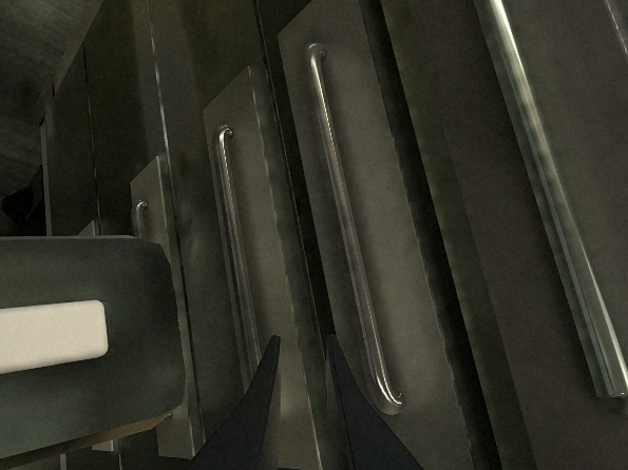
Q1. what is distance of the spot at pixel 627,388 to the camera
Measure in centimetres. Tell me briefly.
A1. Depth: 12.4 centimeters.

Q2. what is distance of the spot at pixel 225,135 to the camera
Measure in centimetres. Tell me briefly.
A2. Depth: 28.4 centimeters.

Q3. what is distance of the spot at pixel 356,388 to the camera
Measure in centimetres. Tell me briefly.
A3. Depth: 12.6 centimeters.

